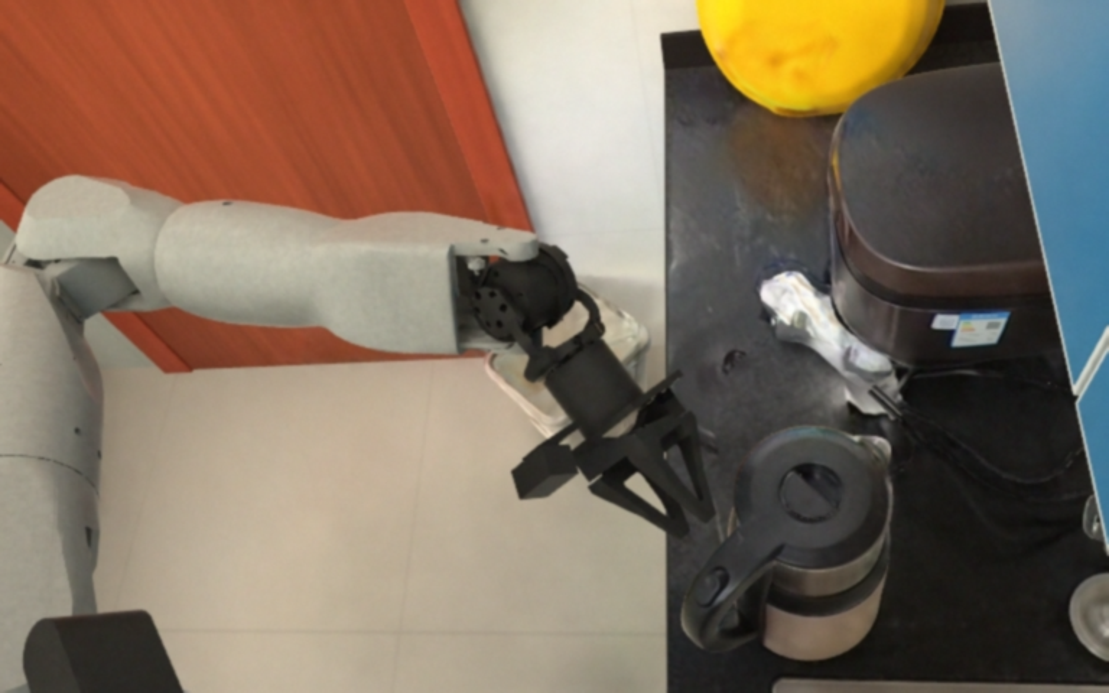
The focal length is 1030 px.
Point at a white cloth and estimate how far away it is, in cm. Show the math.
Location: (799, 314)
Edge pixels: (762, 284), (885, 382)
Span in pixels = sqrt((885 - 762)^2 + (382 - 284)^2) = 157 px
Physical span ≈ 17.9 cm
Depth = focal length * physical span / span in pixels = 1030 * 17.9 / 157 = 117.4 cm
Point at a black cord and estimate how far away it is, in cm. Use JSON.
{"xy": [927, 420], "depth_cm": 110.6}
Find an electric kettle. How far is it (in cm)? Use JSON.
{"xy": [828, 553], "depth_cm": 81.4}
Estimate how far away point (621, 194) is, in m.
1.701
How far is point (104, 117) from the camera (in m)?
1.582
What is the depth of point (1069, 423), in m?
1.089
